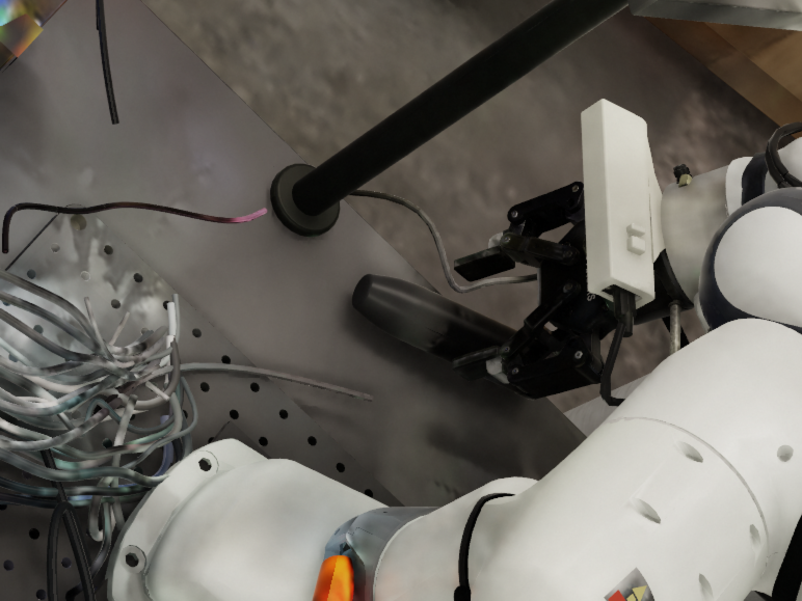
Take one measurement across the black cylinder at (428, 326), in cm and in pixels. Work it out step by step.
True size ~ 3.8 cm
Endpoints: (418, 348), (442, 296)
Size in pixels = sqrt((442 - 418)**2 + (348 - 296)**2) = 57 px
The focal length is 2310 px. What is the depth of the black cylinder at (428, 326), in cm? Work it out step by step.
Depth = focal length * true size / size in pixels = 2310 * 3.8 / 57 = 154.0 cm
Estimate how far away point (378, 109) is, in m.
2.68
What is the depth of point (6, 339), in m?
1.37
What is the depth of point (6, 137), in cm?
144.3
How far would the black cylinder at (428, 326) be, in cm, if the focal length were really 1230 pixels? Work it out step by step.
Depth = focal length * true size / size in pixels = 1230 * 3.8 / 57 = 82.0 cm
